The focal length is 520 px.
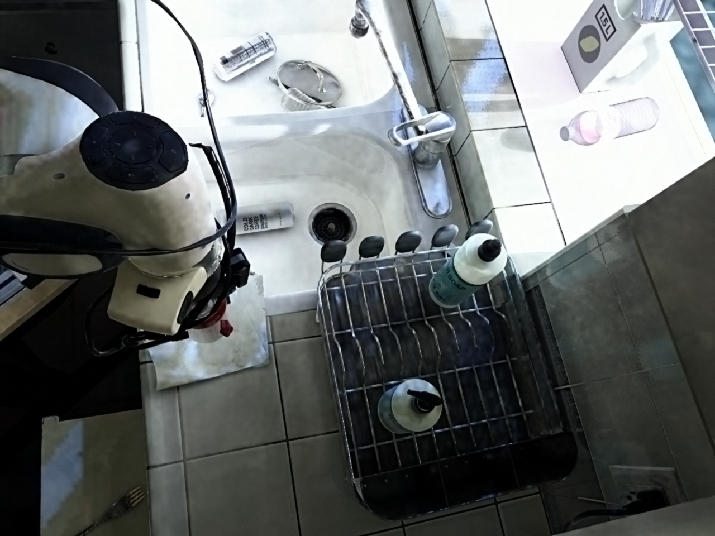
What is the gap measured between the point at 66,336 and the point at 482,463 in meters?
1.430

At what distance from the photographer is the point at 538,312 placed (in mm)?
791

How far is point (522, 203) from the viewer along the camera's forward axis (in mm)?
894

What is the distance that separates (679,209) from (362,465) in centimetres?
53.9

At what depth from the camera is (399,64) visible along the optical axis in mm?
895

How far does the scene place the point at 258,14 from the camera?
49.78 inches

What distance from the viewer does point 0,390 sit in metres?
1.090

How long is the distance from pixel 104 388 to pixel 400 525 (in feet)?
3.961

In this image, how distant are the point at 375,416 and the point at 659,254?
0.458 meters

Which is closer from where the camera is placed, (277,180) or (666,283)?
(666,283)

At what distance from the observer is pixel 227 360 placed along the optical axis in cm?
82.0

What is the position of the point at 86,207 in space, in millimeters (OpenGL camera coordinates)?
(-196, 43, -374)

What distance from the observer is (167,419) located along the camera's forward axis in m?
0.781

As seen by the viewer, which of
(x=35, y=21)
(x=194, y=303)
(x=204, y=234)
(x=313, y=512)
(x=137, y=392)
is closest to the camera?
(x=204, y=234)

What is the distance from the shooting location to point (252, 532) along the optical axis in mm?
748

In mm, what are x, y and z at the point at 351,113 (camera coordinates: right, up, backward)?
(-13, 302, -1012)

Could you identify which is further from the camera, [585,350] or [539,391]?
[539,391]
